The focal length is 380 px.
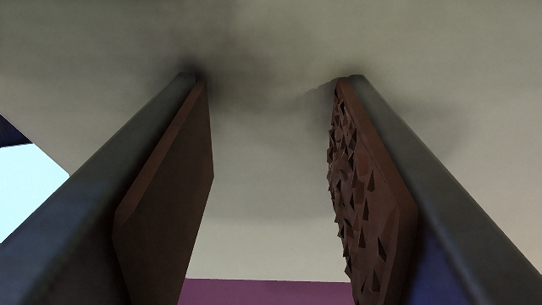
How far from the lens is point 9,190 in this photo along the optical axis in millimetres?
340

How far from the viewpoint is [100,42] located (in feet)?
0.24

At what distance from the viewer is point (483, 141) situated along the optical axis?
103 millimetres

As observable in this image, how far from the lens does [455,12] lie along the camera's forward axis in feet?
0.21

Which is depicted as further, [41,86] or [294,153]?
[294,153]

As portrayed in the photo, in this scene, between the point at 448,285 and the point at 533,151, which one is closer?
the point at 448,285

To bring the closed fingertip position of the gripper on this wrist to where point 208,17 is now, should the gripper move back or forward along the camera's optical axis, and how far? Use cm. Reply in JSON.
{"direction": "back", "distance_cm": 2.0}

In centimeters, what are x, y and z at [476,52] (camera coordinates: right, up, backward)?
(4.0, 1.9, -7.3)

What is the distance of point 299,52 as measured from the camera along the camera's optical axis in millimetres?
74

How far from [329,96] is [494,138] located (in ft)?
0.16

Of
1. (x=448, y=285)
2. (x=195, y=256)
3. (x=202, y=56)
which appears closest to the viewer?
(x=448, y=285)

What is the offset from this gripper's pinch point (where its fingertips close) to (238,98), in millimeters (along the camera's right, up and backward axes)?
(-7, 8, -1)

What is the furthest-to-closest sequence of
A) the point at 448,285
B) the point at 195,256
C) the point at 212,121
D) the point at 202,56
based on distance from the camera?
the point at 195,256
the point at 212,121
the point at 202,56
the point at 448,285

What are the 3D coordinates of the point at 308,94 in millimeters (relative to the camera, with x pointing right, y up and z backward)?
(9, 13, -86)

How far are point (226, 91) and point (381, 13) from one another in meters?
0.04

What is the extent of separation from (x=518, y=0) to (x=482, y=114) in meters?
0.04

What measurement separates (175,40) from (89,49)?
0.72 inches

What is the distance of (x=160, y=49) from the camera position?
0.07 m

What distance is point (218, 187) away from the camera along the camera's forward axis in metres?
0.14

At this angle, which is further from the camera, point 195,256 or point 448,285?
point 195,256

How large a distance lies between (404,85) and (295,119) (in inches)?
1.07

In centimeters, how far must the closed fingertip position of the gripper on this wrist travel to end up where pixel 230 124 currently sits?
1.5

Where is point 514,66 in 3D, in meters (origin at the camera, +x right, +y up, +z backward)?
(0.049, 0.017, -0.076)

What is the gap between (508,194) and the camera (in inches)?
5.34

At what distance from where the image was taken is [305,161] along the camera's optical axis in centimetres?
11.6

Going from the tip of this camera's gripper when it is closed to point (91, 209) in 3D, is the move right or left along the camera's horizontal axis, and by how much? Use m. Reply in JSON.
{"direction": "left", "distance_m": 0.018}
